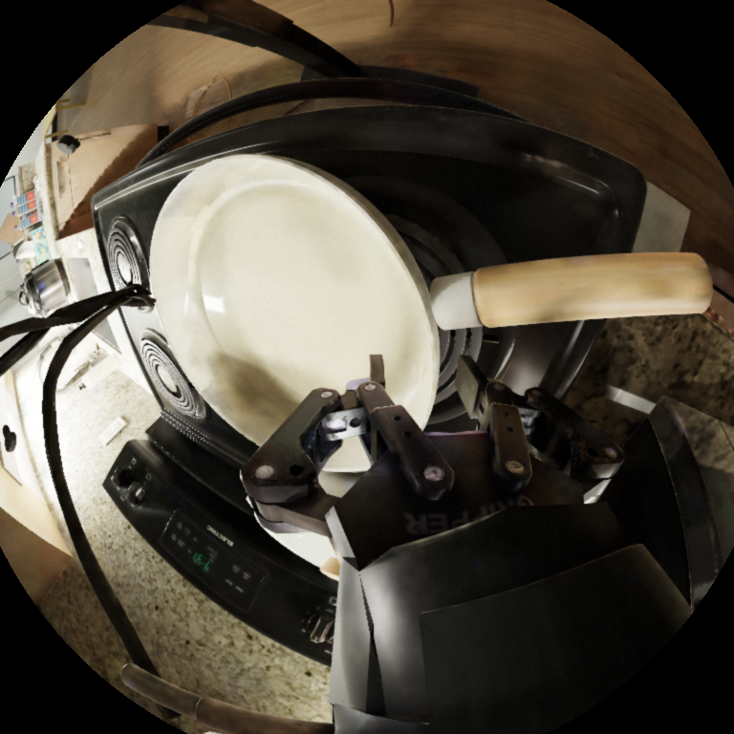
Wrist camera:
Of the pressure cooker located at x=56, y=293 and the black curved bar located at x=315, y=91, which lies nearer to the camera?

The black curved bar.

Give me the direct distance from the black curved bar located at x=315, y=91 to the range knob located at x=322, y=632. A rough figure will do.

Approximately 26 inches.

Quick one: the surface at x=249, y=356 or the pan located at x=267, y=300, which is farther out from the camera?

The surface at x=249, y=356.

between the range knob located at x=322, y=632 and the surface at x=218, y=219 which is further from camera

The range knob located at x=322, y=632.

